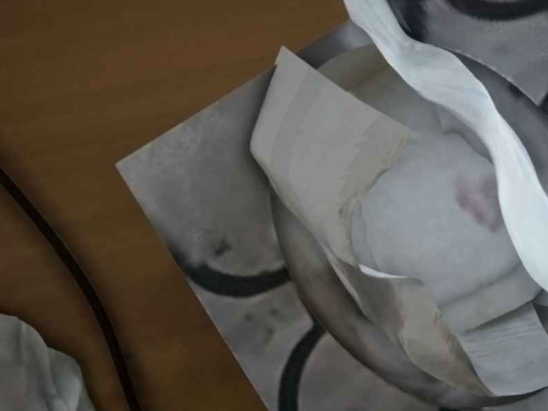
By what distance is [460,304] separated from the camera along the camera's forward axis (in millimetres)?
478

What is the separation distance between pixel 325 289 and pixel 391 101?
52mm

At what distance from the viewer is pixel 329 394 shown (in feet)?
1.536

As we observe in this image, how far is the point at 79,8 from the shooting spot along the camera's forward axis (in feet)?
2.047

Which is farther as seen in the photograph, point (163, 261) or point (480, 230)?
point (163, 261)

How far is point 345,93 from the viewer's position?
17.28 inches

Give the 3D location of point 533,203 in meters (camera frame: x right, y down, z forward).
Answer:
(0.056, 0.000, 0.441)

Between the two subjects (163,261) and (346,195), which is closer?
(346,195)

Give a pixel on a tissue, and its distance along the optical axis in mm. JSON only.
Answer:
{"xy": [489, 329], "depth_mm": 473}

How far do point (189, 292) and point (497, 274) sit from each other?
0.150 metres

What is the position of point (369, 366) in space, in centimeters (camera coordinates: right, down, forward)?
(2.2, 3.8, 47.8)

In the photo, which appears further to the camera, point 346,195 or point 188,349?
point 188,349

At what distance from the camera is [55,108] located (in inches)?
24.37

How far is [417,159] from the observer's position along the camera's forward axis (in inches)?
19.15

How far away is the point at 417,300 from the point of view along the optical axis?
0.425m

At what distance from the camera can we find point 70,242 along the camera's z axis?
61.2 centimetres

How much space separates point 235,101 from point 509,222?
0.095m

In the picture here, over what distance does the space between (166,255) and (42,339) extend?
4.5 cm
